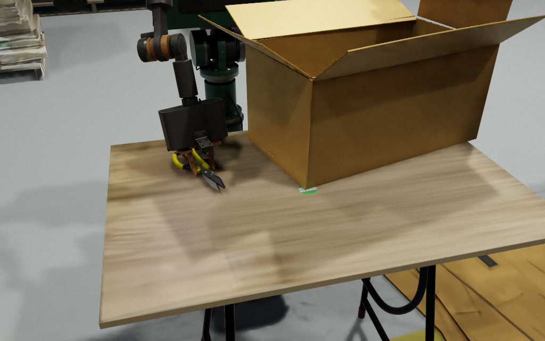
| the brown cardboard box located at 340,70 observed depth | 94.0 centimeters |
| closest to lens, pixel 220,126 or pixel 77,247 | pixel 220,126 |
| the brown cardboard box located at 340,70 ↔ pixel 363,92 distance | 11.9 centimeters |
